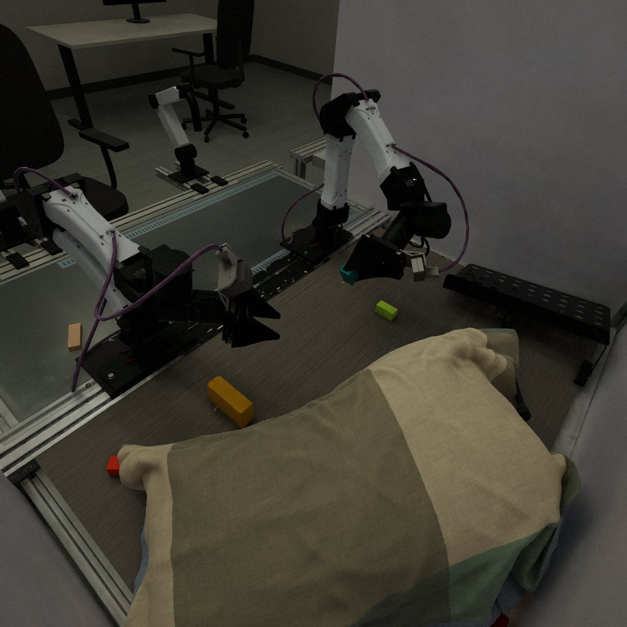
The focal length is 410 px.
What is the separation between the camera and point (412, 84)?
3.777 feet

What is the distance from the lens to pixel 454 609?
1.709ft

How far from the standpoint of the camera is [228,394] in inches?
30.87

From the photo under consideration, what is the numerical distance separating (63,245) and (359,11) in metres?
1.01

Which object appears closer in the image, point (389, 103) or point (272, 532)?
point (272, 532)

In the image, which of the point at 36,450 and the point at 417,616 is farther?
the point at 36,450

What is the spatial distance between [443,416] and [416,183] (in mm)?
529

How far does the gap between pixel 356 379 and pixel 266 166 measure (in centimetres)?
125.1

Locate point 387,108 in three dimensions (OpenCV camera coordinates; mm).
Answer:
(224, -622, 1236)

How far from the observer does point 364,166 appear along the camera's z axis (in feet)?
4.58

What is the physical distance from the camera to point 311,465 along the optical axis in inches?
21.31

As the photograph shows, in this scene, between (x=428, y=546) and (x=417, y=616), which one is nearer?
(x=428, y=546)

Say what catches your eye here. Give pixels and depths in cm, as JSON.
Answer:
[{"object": "yellow-orange block", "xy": [234, 400], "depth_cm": 77.4}, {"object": "black stand", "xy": [589, 332], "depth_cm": 90.8}]

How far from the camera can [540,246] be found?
1147mm

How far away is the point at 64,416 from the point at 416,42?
1.23 metres

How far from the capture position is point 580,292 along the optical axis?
1.14 metres

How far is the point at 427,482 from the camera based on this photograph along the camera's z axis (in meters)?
0.51

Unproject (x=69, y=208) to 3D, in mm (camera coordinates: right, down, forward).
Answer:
(-413, -178, 689)
